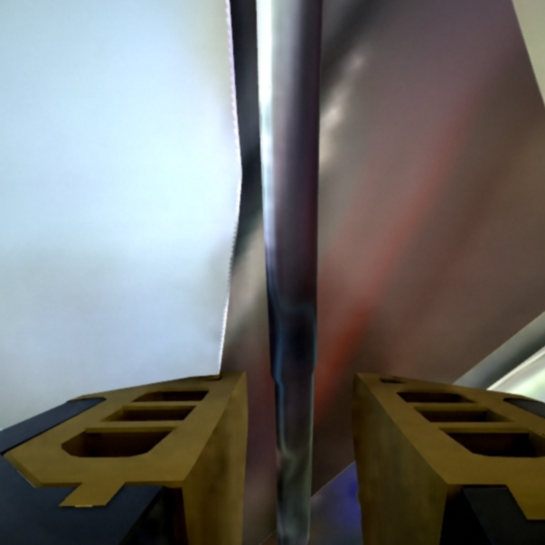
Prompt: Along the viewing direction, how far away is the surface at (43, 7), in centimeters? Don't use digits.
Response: seven centimetres

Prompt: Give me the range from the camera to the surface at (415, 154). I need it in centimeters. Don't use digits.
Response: eight centimetres

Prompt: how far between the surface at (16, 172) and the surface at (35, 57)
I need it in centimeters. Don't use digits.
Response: two centimetres

